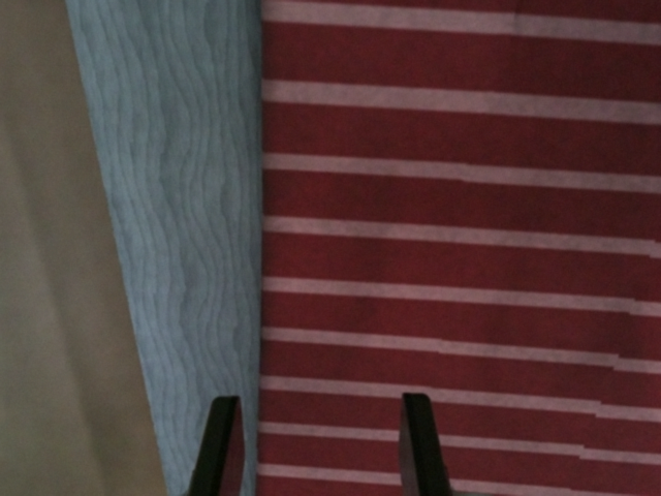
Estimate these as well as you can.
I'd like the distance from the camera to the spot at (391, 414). The spot at (391, 414) sits about 27.8 cm away.
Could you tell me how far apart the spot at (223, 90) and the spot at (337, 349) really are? Roughly 11.6 cm.
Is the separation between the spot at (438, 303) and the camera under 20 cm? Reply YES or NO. NO.
